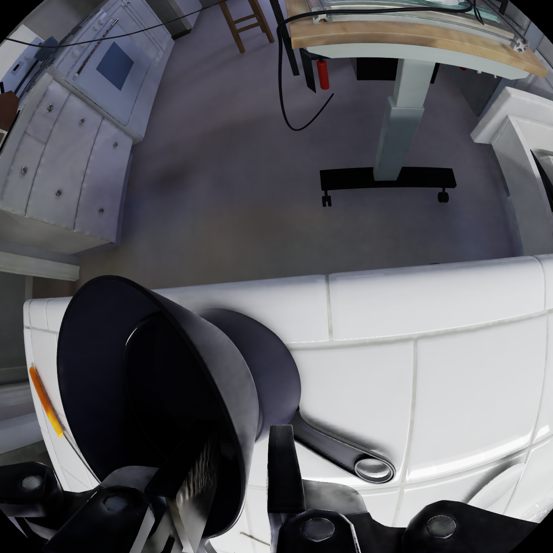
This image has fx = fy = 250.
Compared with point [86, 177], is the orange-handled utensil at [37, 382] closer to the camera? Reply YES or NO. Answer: YES
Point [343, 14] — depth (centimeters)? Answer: 26.7 cm from the camera.
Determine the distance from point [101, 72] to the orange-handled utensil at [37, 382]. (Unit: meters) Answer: Close to 1.715 m.
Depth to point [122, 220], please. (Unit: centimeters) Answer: It's about 139.4 cm away.
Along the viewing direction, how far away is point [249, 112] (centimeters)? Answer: 125.4 cm, roughly.
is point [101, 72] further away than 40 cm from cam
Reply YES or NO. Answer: YES
